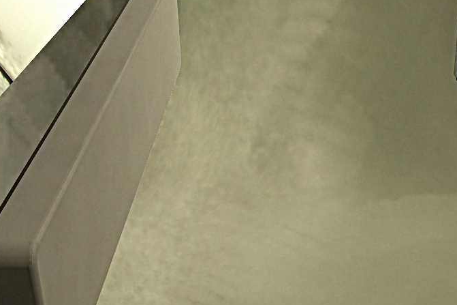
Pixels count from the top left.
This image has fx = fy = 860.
[request] How far are the pincers' tips from the spot at pixel (338,168) in meters?
[reply] Around 0.075 m to the spot at pixel (338,168).
